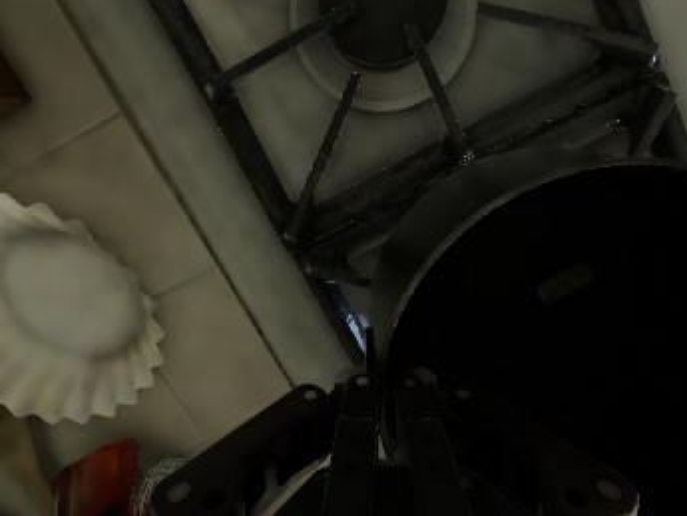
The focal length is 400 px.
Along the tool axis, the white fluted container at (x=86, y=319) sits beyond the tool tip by 81 millimeters.
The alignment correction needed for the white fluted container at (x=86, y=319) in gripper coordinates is 200 millimeters left and 29 millimeters down.
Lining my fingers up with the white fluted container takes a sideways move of 200 millimeters left.
